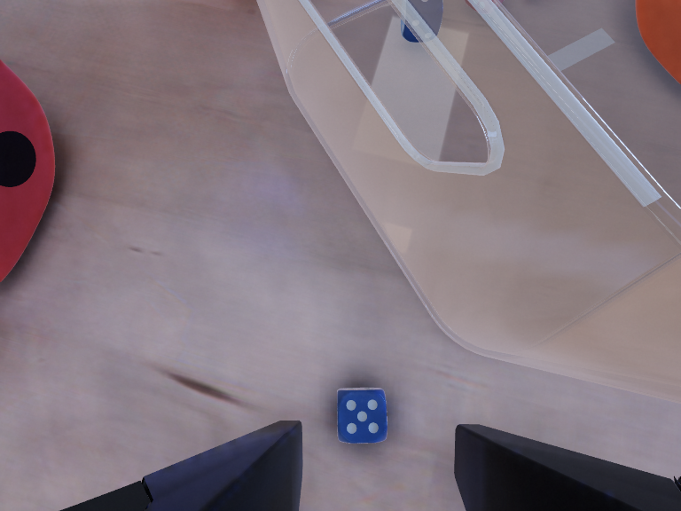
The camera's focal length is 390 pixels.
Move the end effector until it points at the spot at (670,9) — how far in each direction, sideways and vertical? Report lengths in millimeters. 110 to the right; 115 up
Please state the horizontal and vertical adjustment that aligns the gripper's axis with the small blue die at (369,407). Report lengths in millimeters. 1 to the right; 11 down
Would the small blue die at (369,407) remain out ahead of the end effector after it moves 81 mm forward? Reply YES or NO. NO
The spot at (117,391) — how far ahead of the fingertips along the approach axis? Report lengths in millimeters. 50
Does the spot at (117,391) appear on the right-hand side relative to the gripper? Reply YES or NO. NO
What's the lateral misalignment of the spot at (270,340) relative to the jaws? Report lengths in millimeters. 30 to the left
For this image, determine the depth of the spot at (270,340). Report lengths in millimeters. 128
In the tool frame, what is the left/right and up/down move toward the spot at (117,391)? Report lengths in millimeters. 77 to the left; 13 down
